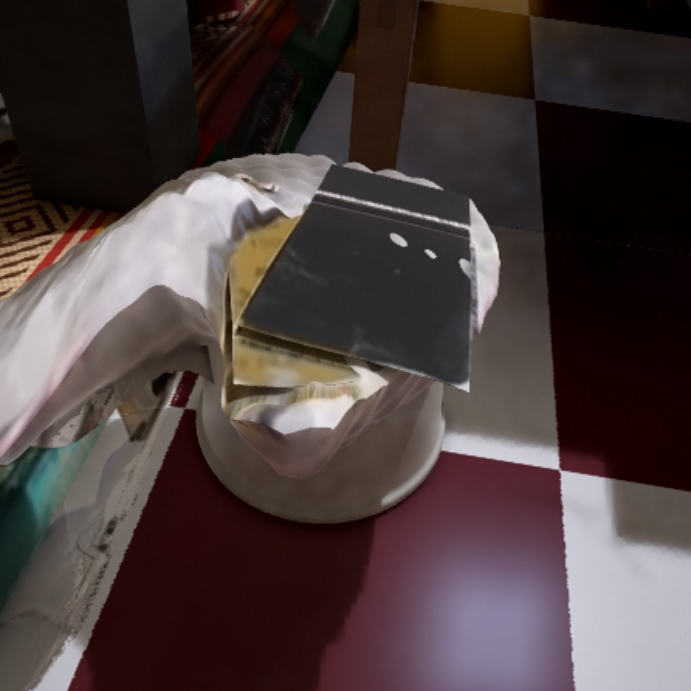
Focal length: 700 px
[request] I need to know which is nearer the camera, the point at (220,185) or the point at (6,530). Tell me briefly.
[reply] the point at (220,185)
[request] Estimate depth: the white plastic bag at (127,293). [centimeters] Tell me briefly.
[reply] Roughly 39.7cm.
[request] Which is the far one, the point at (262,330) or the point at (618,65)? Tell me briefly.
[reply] the point at (618,65)
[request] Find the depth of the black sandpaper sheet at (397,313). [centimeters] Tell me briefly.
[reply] Somewhere near 39.1cm.
